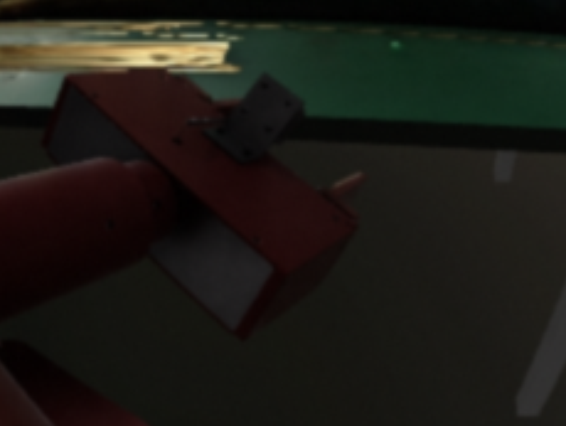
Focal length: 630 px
depth from camera for the spot at <129, 18>
Use mm.

749 mm

Tell me the distance from the viewpoint to the spot at <237, 313>. Use mm.

261 mm

camera to the spot at <75, 8> longer than camera to the spot at <87, 131>? Write 1 for yes and 0 for no.

1

What's the camera's distance to the spot at <249, 222>? Use mm.

260 mm

Estimate the distance that separates the spot at <328, 215> and the spot at <249, 222>. Use mm.

52 mm

Could you estimate how far the spot at <60, 109> is from the camera? Use mm.

287 mm

